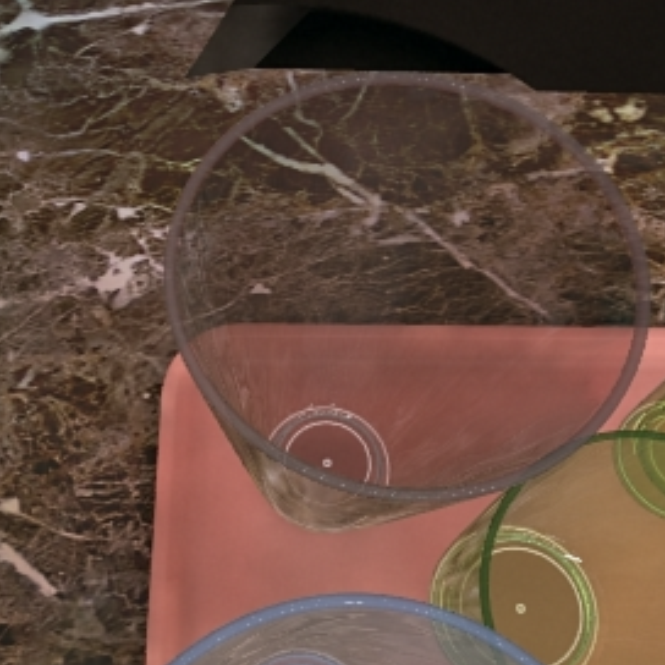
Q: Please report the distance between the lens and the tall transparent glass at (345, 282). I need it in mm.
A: 173
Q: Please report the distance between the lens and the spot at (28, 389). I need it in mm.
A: 235
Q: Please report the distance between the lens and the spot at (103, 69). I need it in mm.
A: 322
